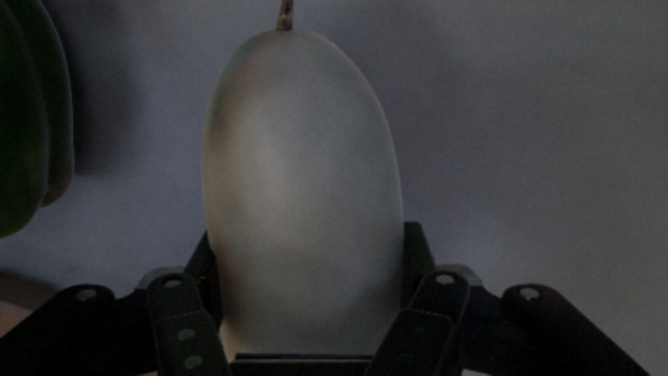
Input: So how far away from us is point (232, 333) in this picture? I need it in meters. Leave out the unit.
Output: 0.163
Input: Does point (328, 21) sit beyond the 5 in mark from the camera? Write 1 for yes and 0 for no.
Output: 1
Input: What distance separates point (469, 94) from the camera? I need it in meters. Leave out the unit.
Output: 0.223
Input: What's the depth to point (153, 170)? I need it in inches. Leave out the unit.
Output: 9.4
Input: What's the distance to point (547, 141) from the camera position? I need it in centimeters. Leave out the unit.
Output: 23.3
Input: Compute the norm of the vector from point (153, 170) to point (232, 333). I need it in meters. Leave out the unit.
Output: 0.101
